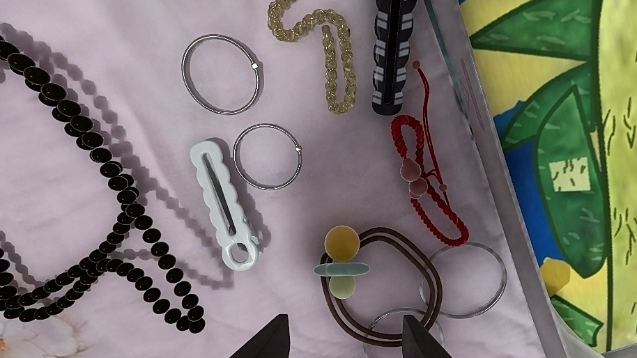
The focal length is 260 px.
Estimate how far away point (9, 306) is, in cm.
11.6
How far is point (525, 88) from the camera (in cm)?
10.3
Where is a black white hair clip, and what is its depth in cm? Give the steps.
Pixel: (387, 102)
Opposite edges: (374, 24), (413, 25)
Apparent span = √((413 − 374)² + (25 − 24)²) = 39 px
Physical span ≈ 1.5 cm
Depth = focal length × physical span ÷ apparent span = 260 × 1.5 ÷ 39 = 10.0 cm
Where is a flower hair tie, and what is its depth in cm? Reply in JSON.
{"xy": [340, 283], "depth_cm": 10.9}
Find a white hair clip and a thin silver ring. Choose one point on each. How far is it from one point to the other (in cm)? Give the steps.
White hair clip: at (201, 151), depth ≈ 11.0 cm
Thin silver ring: at (237, 142), depth ≈ 11.3 cm
Offset in the image plane ≈ 1.5 cm
Depth offset = 11.3 − 11.0 = 0.3 cm
Total distance = √(offset in the image plane² + depth offset²) = √(1.5² + 0.3²) = 1.5 cm
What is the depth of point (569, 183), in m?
0.11
